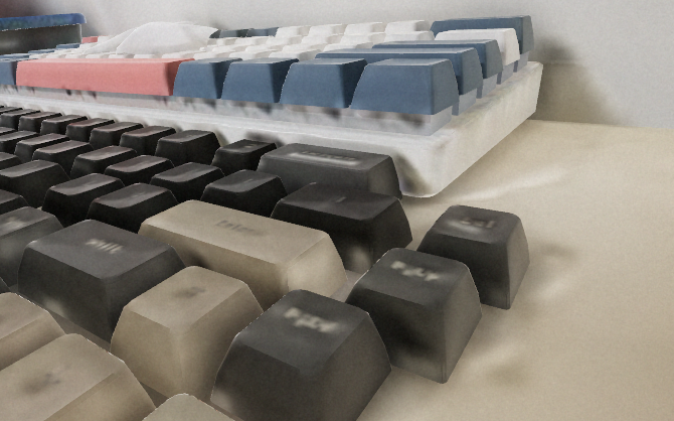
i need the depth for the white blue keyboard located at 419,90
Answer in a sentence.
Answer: The white blue keyboard located at 419,90 sits about 11.2 centimetres away.
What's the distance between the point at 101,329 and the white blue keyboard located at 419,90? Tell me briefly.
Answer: Somewhere around 8.6 centimetres.
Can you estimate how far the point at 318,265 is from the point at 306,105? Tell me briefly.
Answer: Looks like 6.6 centimetres.
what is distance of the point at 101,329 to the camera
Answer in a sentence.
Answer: I'd estimate 6.7 centimetres.
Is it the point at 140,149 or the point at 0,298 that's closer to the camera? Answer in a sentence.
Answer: I'd say the point at 0,298.
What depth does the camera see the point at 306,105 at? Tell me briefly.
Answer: Maybe 12.9 centimetres.
